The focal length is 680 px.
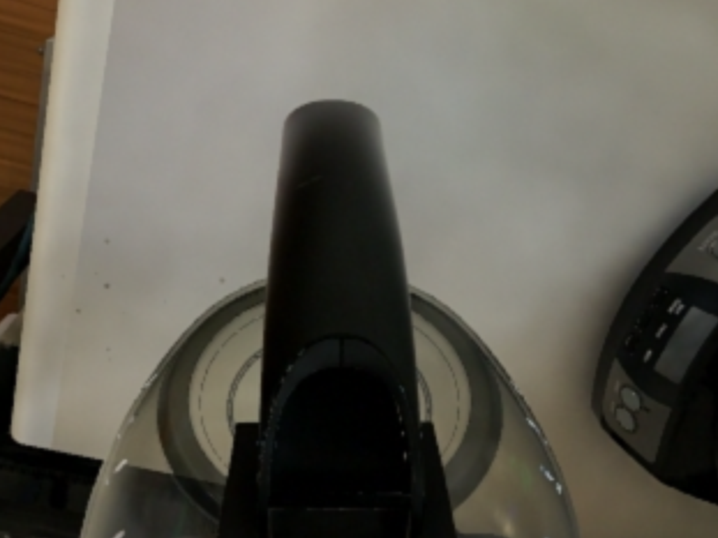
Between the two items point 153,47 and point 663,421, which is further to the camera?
point 663,421

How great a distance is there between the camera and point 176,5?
27.6 centimetres

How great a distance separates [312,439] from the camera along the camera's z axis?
117mm

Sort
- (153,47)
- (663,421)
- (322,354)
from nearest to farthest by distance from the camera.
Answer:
(322,354) → (153,47) → (663,421)

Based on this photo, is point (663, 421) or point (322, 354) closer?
point (322, 354)

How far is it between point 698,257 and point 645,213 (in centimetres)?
3.2

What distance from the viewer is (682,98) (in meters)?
0.309

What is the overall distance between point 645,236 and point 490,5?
0.138 metres

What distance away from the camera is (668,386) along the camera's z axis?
0.331 meters

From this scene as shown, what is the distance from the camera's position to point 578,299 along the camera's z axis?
0.353 m

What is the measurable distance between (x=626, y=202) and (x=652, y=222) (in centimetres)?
1.8

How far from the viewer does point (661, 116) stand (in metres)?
0.312

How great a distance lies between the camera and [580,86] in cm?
30.4

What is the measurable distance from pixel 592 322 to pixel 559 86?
0.126 metres

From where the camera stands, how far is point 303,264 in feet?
0.413

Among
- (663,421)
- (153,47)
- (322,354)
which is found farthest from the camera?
(663,421)

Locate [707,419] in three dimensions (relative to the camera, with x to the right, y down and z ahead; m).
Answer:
(0.164, 0.071, 0.333)

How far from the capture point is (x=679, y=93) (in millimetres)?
308

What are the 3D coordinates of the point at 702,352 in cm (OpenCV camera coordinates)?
(15.6, 3.8, 31.9)

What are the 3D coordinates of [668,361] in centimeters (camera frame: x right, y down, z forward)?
(14.4, 4.3, 32.8)

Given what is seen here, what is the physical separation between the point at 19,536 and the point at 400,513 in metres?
0.326

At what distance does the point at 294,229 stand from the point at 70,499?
1.141ft
